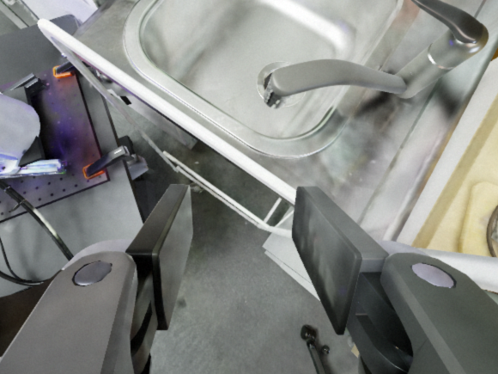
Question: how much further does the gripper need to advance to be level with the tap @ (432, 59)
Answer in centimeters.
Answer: 23.8 cm

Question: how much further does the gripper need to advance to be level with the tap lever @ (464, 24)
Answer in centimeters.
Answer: 20.7 cm

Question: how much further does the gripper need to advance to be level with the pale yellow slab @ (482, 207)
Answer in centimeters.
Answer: 19.1 cm

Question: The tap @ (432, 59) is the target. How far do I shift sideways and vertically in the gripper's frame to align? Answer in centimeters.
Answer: right 25.5 cm, up 8.8 cm

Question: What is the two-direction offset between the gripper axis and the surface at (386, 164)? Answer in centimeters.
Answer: right 22.7 cm, down 5.0 cm

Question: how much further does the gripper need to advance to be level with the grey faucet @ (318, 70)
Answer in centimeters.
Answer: 13.5 cm

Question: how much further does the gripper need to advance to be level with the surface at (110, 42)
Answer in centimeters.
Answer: 33.1 cm

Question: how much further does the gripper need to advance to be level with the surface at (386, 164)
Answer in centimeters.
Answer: 23.4 cm

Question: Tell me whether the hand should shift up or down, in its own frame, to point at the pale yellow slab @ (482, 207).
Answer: down

